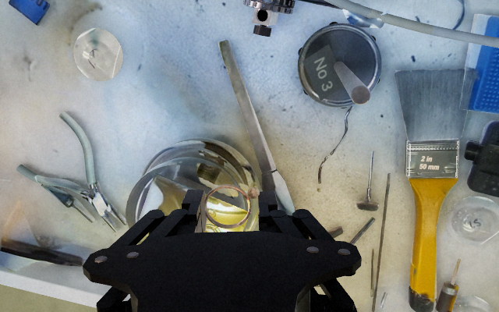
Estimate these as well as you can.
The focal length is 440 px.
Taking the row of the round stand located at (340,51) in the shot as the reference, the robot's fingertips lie below it.
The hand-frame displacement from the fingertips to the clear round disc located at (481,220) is 222 millimeters to the right, 92 millimeters down and 171 millimeters forward.
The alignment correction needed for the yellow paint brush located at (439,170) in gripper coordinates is 178 millimeters to the right and 44 millimeters down.
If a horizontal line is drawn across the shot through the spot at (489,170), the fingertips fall below it.
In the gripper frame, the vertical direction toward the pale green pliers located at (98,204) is down.
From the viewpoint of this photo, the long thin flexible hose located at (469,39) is 237 millimeters away.
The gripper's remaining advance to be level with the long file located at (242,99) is 210 millimeters.
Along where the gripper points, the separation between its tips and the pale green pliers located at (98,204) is 224 millimeters.
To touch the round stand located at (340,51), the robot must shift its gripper 87 millimeters to the right, 59 millimeters up and 192 millimeters forward.
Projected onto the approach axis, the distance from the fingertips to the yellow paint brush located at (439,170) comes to 174 millimeters.
